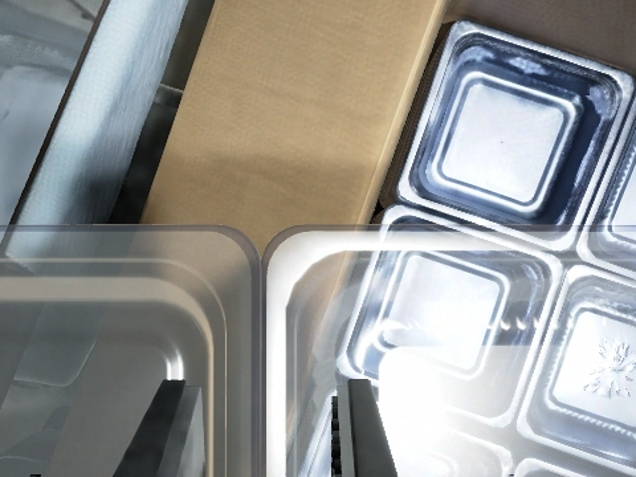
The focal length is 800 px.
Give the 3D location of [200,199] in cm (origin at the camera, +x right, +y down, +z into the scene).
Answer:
(-5.1, -1.7, 34.5)

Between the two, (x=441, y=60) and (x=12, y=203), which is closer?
(x=441, y=60)

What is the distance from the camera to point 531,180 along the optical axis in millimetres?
466

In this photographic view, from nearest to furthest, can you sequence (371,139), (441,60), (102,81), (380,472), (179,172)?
1. (380,472)
2. (371,139)
3. (179,172)
4. (441,60)
5. (102,81)

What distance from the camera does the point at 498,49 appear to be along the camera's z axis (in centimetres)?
44.2

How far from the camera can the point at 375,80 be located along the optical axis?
11.70 inches

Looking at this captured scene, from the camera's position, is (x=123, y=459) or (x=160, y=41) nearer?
(x=123, y=459)

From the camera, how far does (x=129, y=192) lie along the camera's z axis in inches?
46.23

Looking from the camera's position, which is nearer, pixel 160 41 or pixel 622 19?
pixel 622 19

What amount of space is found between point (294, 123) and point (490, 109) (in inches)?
7.32

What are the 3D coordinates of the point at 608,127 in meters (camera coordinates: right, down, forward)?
(0.158, -0.060, 0.435)

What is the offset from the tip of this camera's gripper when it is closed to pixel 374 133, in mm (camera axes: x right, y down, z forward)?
(30, -76, 140)

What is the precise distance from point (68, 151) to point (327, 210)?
10.24 inches

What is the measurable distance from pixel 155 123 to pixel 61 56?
0.646ft

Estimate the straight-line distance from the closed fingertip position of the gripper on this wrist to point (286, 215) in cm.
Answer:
16.6

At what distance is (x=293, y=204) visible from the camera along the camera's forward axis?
312mm

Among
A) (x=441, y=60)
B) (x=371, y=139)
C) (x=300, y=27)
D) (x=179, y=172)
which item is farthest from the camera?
(x=441, y=60)

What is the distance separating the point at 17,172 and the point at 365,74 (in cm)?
97.7

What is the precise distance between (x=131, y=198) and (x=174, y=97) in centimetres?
18.3

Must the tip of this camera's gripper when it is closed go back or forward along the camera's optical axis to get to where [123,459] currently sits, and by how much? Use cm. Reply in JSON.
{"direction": "back", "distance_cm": 2.7}

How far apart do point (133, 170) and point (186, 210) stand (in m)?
0.859

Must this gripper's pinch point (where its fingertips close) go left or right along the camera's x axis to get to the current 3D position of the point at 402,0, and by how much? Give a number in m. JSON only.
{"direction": "right", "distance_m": 0.041}

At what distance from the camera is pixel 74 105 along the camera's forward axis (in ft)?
1.647

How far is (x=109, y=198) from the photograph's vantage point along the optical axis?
1.842 ft

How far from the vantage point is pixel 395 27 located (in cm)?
29.6

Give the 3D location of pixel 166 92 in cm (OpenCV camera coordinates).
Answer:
(-23.7, -22.9, 124.9)

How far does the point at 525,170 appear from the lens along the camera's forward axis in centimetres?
46.6
